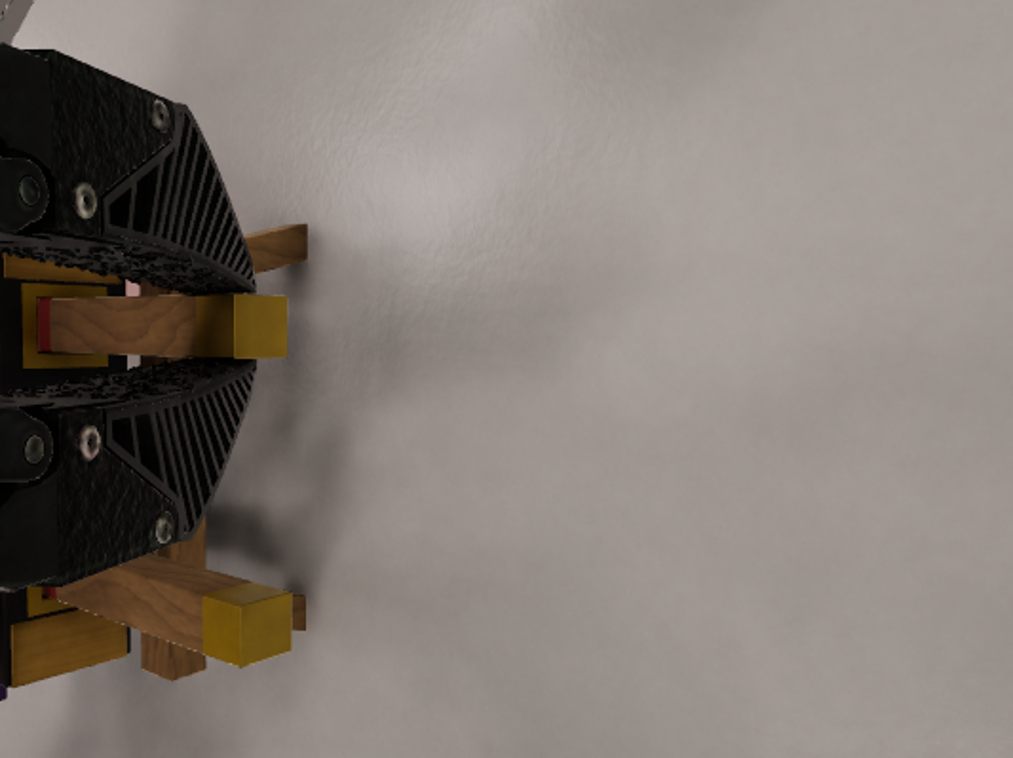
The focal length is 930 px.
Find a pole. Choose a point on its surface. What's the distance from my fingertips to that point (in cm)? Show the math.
Where the fingertips would meet: pixel (226, 326), depth ≈ 20.2 cm
Pole: pixel (213, 331), depth ≈ 18.6 cm
Ahead = object depth - fingertip depth = 18.6 - 20.2 = -1.6 cm
Right of the fingertips ≈ 0.3 cm
Down from the fingertips ≈ 0.2 cm
Total distance = sqrt(ahead^2 + right^2 + down^2) = sqrt((-1.6)^2 + 0.3^2 + 0.2^2) = 1.6 cm
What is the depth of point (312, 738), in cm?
31.2
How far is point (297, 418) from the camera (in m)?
0.311
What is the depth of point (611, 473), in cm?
23.8
